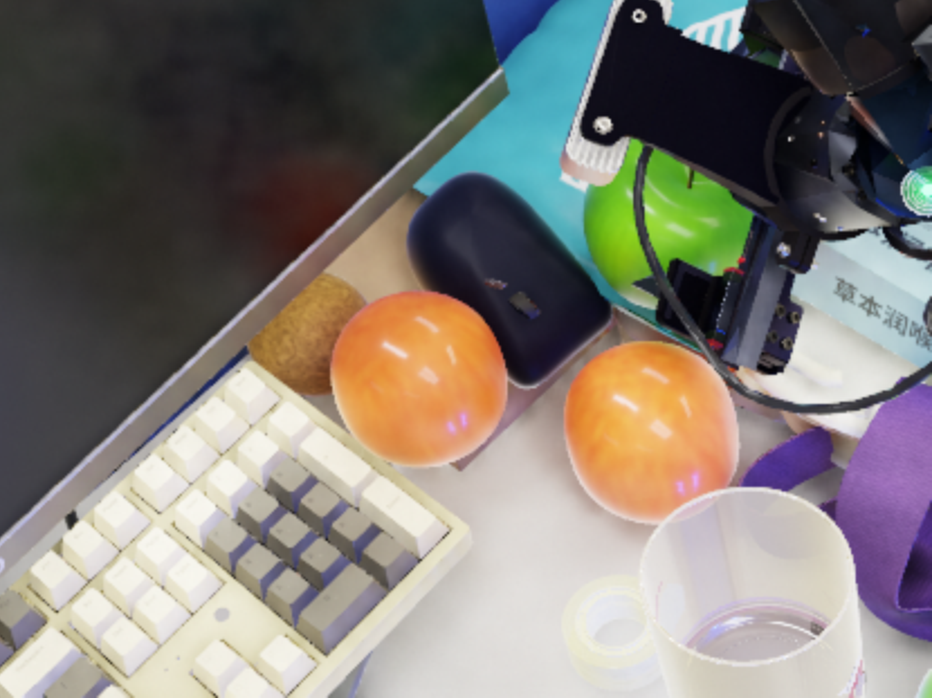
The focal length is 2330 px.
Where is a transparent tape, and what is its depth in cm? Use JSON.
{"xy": [591, 656], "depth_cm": 95.1}
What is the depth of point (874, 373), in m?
0.957
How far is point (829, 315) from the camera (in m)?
0.965
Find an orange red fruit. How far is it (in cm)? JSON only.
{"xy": [418, 402], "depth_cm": 97.6}
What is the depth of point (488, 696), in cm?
97.2
